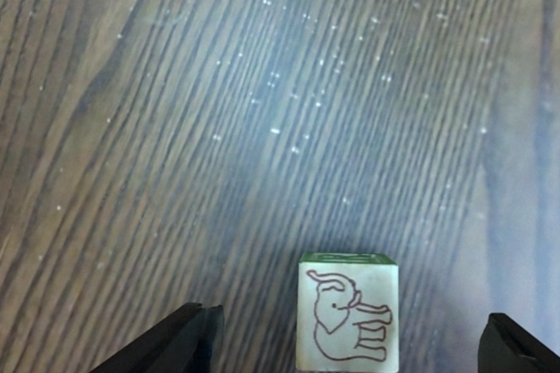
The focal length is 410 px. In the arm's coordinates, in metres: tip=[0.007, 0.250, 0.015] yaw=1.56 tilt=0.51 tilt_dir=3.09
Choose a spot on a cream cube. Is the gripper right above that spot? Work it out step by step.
Cream cube: at (335, 329)
Spot straight below the gripper: (343, 301)
Offset right in the image ~ -0.002 m
Offset up in the image ~ -0.008 m
Image right, in the arm's axes = (cos(yaw), sin(yaw)) = (cos(1.56), sin(1.56)) = (0.011, 1.000)
Image up, in the arm's axes = (-sin(yaw), cos(yaw)) = (-1.000, 0.011)
Move = offset right * image right + offset up * image up = -0.002 * (0.011, 1.000) + (-0.008) * (-1.000, 0.011) = (0.008, -0.002) m
Goal = tip + move = (0.007, 0.250) + (0.008, -0.002) = (0.015, 0.248) m
Length of the move = sqrt(0.008**2 + (-0.002)**2) = 0.008 m
Lined up (within 0.02 m)? 0.008 < 0.02, so yes
